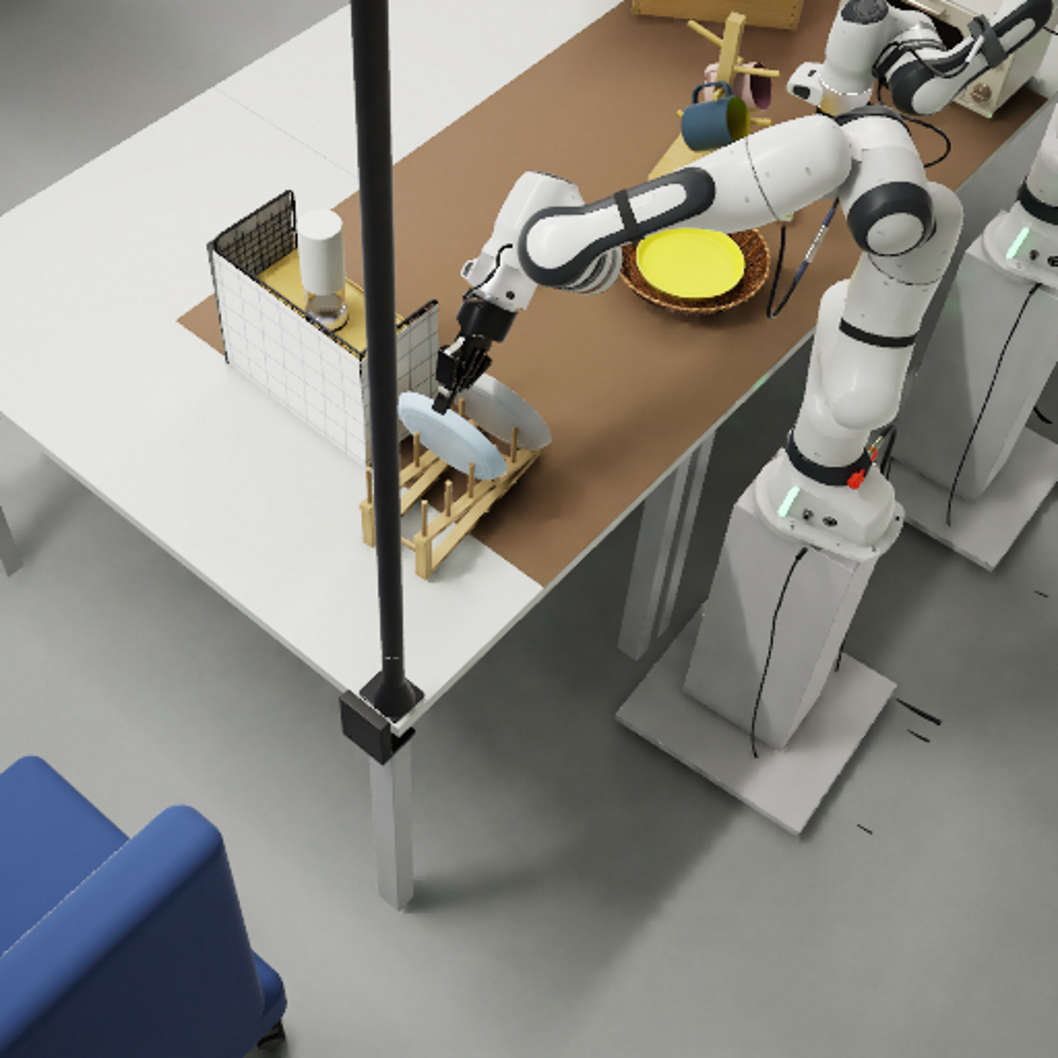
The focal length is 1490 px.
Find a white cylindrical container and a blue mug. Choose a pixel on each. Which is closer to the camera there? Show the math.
White cylindrical container: at (317, 234), depth ~ 210.6 cm
Blue mug: at (720, 114), depth ~ 253.5 cm
Comparison: 210.6 < 253.5
Closer: white cylindrical container
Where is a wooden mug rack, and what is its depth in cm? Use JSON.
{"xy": [734, 19], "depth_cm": 247.8}
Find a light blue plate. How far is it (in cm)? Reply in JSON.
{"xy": [453, 443], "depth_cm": 211.3}
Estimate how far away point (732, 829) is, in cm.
278.9
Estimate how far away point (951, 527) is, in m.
3.195
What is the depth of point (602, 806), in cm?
280.2
